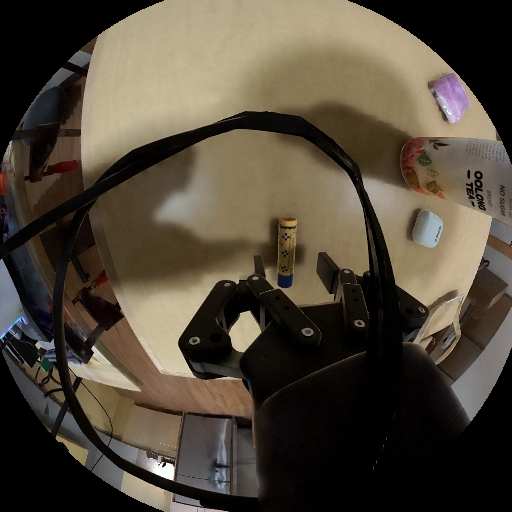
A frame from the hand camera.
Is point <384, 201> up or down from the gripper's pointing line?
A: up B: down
A
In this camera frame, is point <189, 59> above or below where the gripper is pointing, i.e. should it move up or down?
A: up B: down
A
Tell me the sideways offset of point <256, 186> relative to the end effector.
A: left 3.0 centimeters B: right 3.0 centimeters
A
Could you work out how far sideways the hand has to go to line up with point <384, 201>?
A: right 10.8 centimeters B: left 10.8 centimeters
A
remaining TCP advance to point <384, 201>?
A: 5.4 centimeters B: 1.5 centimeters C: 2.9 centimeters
B
